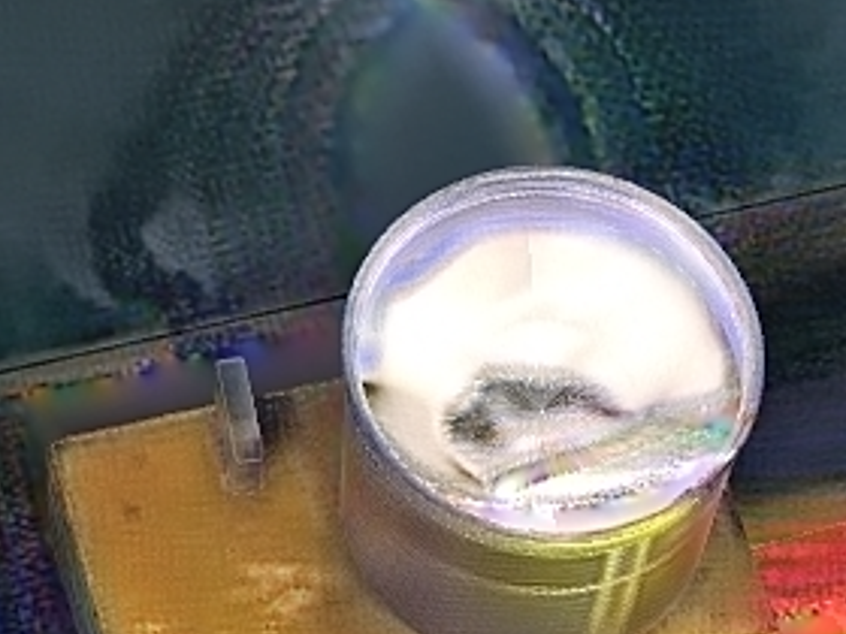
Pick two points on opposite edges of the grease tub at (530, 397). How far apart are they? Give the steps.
True size ≈ 12.6 cm
Edges: (345, 418), (755, 418)
Apparent size = 755 - 345 = 410 px
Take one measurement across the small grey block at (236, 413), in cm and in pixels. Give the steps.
True size ≈ 4.4 cm
Edges: (225, 359), (252, 491)
Apparent size = √((252 - 225)² + (491 - 359)²) = 135 px
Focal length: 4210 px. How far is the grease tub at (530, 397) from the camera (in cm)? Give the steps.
Distance from the camera = focal length · true size / apparent size = 4210 · 12.6 / 410 = 129.4 cm
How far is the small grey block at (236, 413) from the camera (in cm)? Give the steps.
Distance from the camera = focal length · true size / apparent size = 4210 · 4.4 / 135 = 137.2 cm
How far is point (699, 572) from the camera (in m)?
1.37
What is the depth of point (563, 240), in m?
1.33
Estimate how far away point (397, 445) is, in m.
1.30
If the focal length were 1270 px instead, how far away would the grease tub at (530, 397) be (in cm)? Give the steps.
Distance from the camera = focal length · true size / apparent size = 1270 · 12.6 / 410 = 39.0 cm
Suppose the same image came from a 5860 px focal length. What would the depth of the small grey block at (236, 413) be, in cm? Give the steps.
Distance from the camera = focal length · true size / apparent size = 5860 · 4.4 / 135 = 191.0 cm
